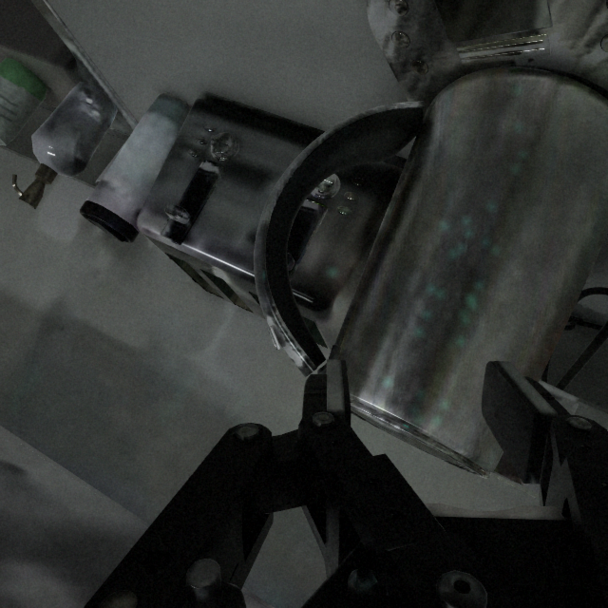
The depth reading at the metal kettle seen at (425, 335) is 253 millimetres.
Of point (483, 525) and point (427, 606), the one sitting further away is point (483, 525).
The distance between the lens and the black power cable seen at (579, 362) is 439 millimetres.
